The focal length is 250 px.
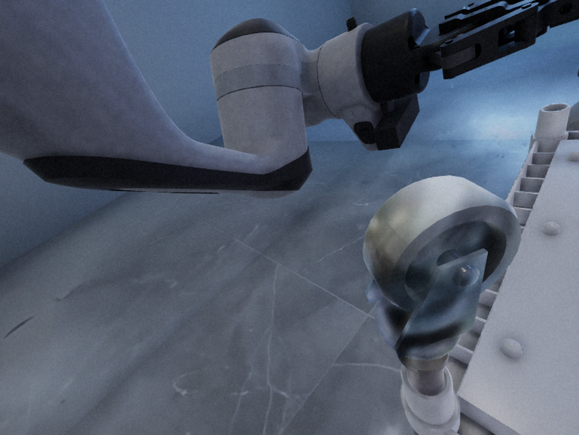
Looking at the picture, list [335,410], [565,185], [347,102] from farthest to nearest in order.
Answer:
[335,410]
[347,102]
[565,185]

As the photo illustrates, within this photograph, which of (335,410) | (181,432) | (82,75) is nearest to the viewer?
(82,75)

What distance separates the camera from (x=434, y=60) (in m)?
0.219

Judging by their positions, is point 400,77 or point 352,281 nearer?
point 400,77

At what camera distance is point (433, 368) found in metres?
0.092

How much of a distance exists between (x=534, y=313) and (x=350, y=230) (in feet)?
3.483

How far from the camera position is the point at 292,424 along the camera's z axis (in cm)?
67.4

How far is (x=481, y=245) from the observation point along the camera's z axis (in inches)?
2.80

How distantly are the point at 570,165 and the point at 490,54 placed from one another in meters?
0.114

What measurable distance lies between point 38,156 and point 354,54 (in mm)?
262

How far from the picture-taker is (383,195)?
131.1 cm

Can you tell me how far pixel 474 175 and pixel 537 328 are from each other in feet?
4.268

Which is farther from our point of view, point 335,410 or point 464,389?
point 335,410

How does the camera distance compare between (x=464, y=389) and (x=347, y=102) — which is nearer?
(x=464, y=389)

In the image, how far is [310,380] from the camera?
2.438ft

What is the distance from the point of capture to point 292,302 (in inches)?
38.79

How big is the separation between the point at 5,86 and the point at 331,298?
0.948m

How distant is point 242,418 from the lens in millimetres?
730

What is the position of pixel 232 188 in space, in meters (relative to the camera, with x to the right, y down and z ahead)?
(-0.048, -0.025, 0.216)

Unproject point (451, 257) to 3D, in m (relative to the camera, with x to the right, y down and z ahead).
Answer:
(0.043, 0.010, 0.067)

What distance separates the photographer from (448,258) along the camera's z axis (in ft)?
0.221

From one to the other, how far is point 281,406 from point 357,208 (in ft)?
2.970

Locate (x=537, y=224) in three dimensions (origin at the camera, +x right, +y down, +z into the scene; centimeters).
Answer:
(17.3, 0.5, 17.8)
